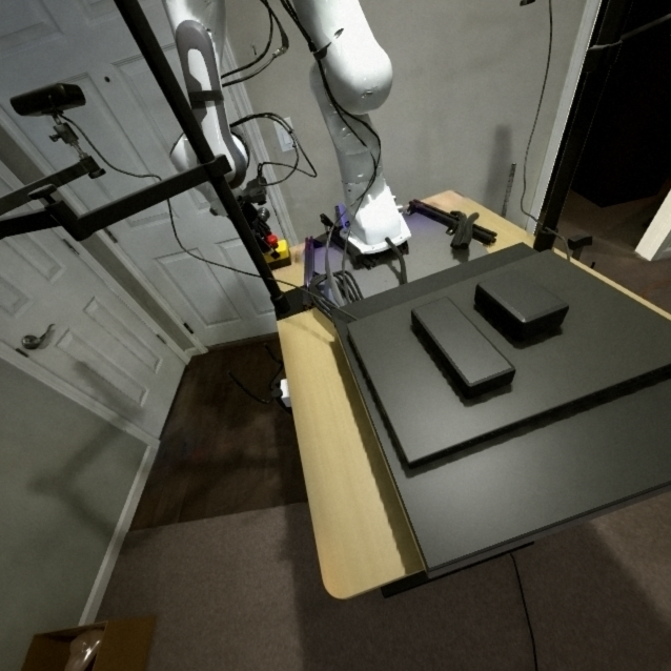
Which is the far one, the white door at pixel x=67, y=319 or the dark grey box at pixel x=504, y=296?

The white door.

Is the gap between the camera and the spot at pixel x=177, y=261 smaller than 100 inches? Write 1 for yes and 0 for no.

1

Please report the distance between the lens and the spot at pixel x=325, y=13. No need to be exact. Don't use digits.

Twenty inches.

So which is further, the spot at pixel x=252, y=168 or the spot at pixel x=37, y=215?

The spot at pixel x=252, y=168.

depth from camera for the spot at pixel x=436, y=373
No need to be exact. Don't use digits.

Sixteen inches.

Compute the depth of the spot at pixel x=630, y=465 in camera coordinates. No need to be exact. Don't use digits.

Twelve inches.

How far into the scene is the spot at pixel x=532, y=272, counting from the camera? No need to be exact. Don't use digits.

Twenty inches.

